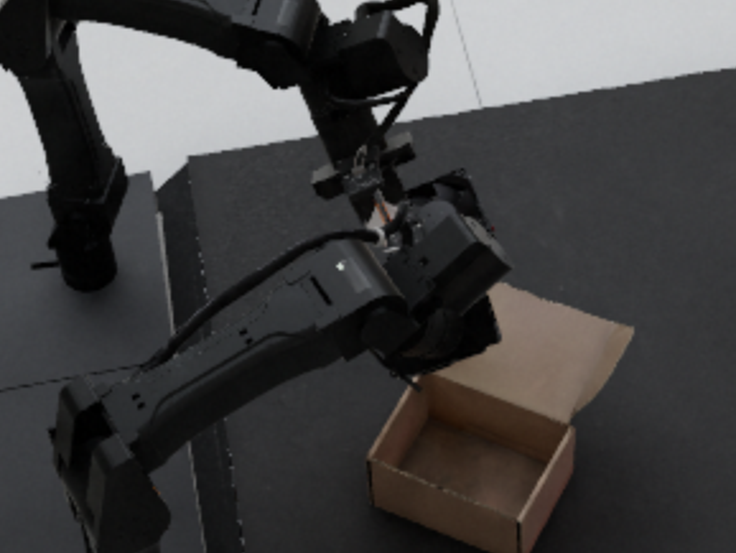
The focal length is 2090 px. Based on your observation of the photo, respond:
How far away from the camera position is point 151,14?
76.76 inches

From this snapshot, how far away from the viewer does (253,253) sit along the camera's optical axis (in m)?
2.377

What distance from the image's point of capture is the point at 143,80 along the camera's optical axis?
8.447ft

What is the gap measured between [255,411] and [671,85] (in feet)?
2.170

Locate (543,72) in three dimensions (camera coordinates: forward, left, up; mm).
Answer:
(2541, -213, 247)

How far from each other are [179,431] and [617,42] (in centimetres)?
112.1

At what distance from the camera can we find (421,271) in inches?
65.80

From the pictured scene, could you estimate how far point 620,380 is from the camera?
7.329ft

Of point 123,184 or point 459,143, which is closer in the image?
point 123,184

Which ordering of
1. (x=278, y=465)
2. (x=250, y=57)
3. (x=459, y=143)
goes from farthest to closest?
(x=459, y=143), (x=278, y=465), (x=250, y=57)

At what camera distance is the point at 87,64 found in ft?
8.520

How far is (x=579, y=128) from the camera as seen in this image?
8.083ft

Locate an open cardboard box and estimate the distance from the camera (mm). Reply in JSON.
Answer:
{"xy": [525, 393], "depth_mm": 2121}

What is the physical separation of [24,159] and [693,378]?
0.842m

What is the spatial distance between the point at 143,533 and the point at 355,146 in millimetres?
491

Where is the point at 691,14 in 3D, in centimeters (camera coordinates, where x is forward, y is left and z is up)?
(258.8, -40.1, 32.5)

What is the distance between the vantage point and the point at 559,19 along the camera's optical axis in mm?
2596

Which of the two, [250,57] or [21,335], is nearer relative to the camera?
[250,57]
